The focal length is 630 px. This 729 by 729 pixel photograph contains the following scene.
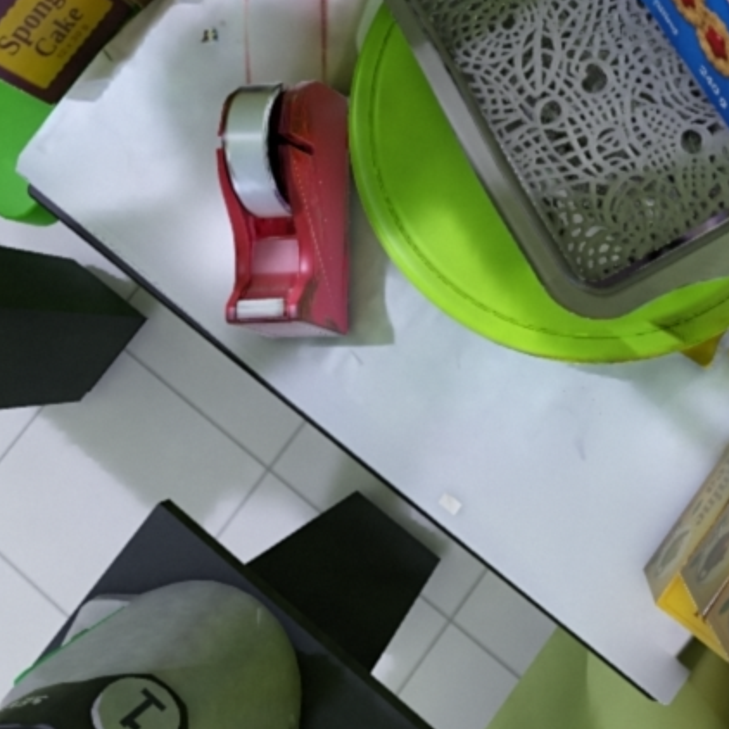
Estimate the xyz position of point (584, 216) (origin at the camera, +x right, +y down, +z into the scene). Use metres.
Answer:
(0.103, -0.070, 0.268)

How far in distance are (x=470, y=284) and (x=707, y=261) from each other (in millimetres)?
161

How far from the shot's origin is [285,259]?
0.435 m

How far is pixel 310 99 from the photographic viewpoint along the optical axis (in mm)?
419

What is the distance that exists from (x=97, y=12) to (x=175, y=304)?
250mm

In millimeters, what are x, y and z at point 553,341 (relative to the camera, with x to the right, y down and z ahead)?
(118, -18, 365)

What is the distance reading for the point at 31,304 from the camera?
0.789m

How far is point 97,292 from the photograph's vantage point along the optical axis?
3.042 feet

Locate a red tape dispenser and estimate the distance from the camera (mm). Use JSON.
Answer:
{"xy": [287, 171], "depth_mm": 404}

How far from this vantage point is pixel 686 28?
0.227m

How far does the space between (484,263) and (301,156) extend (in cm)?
13.6

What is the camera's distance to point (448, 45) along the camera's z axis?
11.30 inches

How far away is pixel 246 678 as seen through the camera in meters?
0.444

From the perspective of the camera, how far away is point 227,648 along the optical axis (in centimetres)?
44.8
